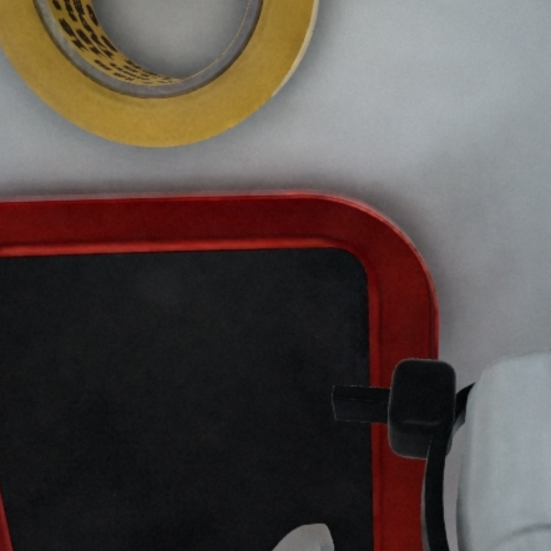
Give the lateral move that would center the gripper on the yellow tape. 42 millimeters left
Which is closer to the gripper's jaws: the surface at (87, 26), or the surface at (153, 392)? the surface at (153, 392)
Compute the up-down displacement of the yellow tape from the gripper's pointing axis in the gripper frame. 66 millimeters up
